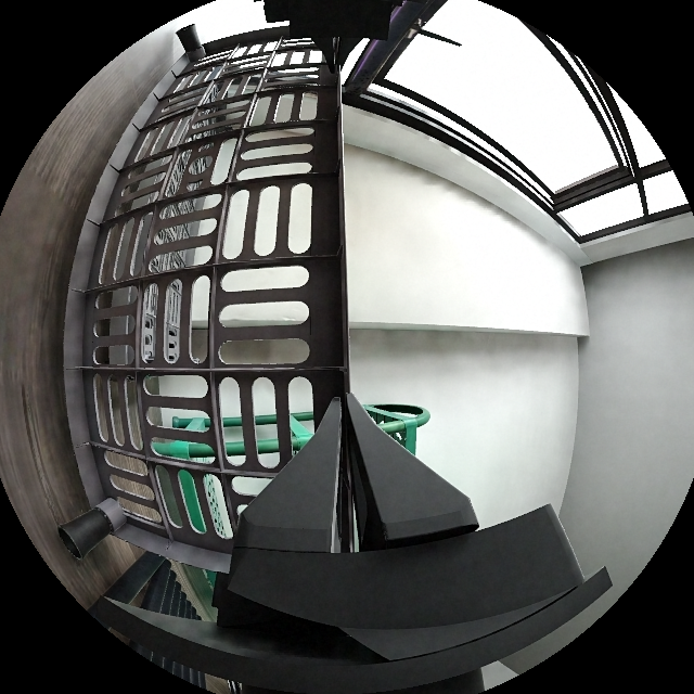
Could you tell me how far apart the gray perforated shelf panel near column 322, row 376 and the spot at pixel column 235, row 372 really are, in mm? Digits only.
46
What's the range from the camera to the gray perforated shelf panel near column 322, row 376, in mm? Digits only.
126
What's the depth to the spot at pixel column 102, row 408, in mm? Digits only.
168
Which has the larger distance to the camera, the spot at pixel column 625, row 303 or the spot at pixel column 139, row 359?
spot at pixel column 625, row 303
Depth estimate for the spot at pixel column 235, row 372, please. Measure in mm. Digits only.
124
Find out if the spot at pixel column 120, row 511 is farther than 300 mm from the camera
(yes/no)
no
